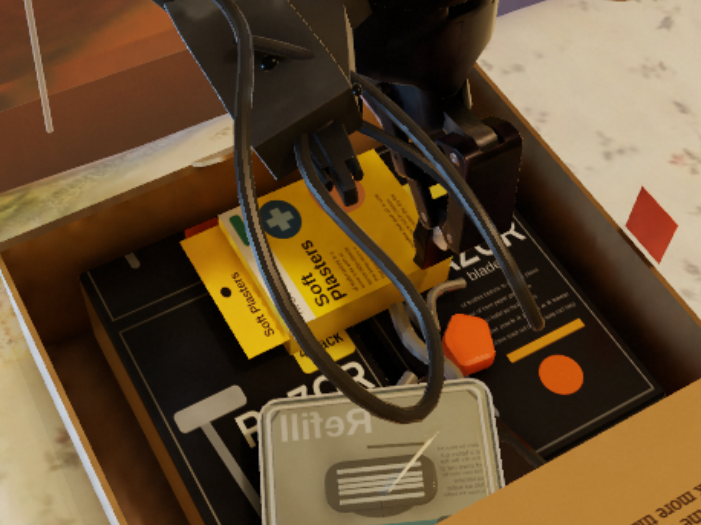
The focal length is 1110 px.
**How far is the point at x=499, y=492 from me, looking through this camera?
[a] 52 cm [b] 22 cm [c] 14 cm [d] 34 cm**
[d] 34 cm

**From the camera, how far is the point at x=97, y=335?
[a] 36 cm [b] 60 cm**
[b] 60 cm

**Could you check if the point at x=643, y=430 is closer to the camera than 20 cm?
[a] No [b] Yes**
[a] No

